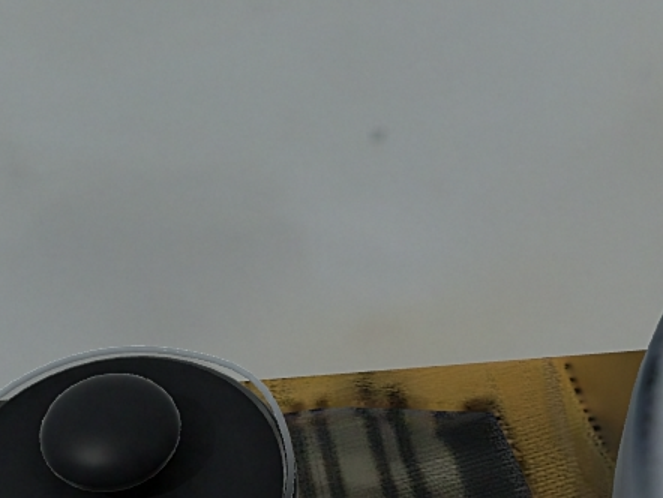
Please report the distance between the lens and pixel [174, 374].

Roughly 22.7 centimeters.

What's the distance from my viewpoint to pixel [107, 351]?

23.0 centimeters or so.

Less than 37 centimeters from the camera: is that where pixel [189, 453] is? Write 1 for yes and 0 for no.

1

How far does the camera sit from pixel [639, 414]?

Approximately 24.6 centimeters.

